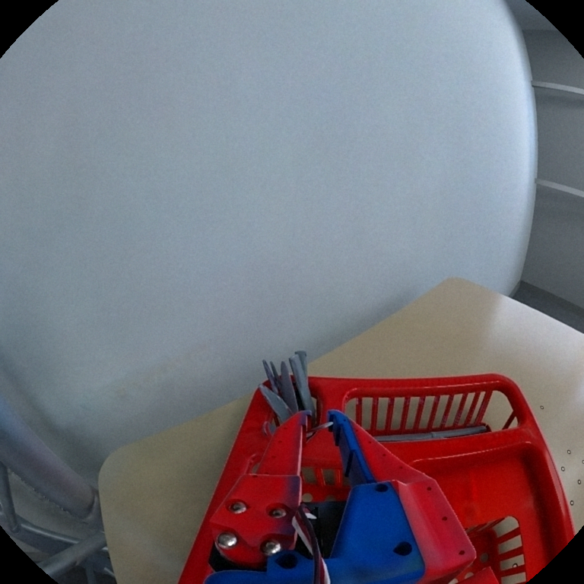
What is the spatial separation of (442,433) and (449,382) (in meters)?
0.062

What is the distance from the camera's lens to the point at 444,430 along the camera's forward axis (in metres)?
0.217

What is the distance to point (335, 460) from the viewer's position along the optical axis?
156 millimetres

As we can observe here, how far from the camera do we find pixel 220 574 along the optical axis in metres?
0.027

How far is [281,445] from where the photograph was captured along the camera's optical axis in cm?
8.9

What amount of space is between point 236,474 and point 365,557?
149 millimetres

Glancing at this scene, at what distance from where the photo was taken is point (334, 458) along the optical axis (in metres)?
0.156

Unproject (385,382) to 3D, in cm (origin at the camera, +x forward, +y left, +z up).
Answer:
(22.1, -8.8, -8.4)

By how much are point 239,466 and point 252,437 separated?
0.091 ft

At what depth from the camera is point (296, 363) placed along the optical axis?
0.219 m

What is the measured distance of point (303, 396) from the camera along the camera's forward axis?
21.6cm

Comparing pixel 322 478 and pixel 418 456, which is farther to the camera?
pixel 322 478

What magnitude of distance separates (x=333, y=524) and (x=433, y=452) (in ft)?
0.498

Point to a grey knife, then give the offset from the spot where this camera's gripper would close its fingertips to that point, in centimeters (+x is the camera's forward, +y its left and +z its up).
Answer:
(287, 390), offset (9.2, 0.6, -2.4)

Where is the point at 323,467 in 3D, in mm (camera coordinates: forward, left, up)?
(158, -23, -129)

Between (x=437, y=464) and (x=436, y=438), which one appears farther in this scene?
(x=436, y=438)

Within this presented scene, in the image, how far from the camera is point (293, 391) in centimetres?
21.5

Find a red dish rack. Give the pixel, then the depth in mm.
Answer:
[485, 461], 134 mm

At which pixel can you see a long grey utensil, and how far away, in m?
[377, 438], 0.222 m

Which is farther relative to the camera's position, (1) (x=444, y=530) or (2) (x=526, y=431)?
(2) (x=526, y=431)
